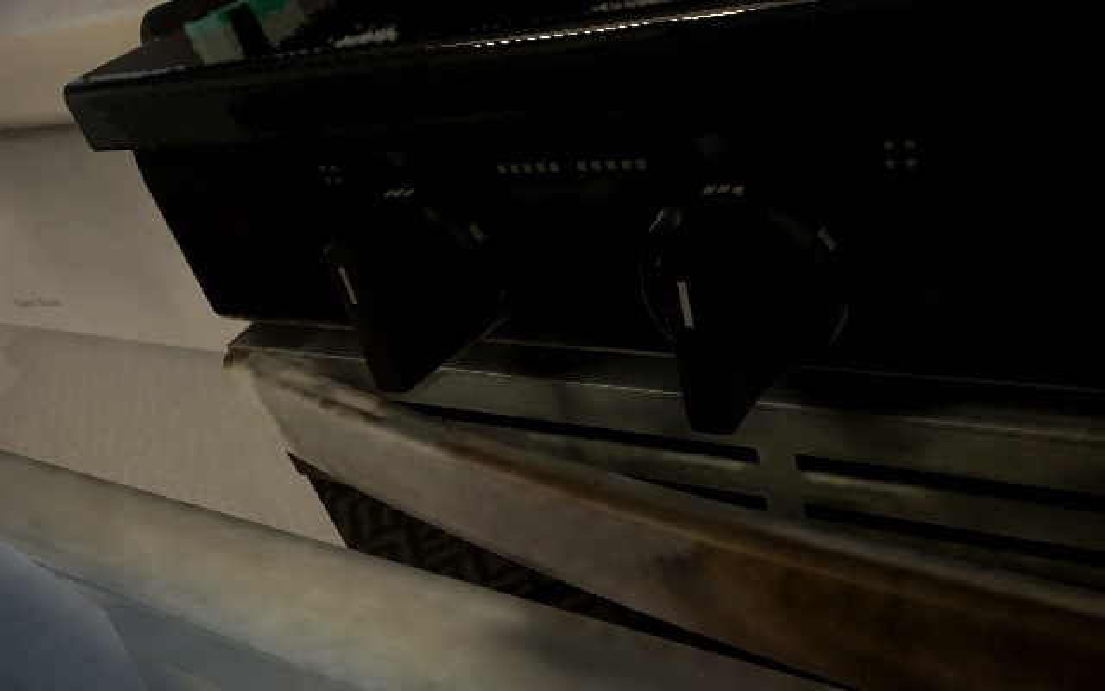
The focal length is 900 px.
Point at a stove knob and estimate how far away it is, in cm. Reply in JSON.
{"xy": [437, 259], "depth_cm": 24.9}
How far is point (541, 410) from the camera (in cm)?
29.5
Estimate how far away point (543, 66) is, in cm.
20.6
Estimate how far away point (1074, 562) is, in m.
0.23
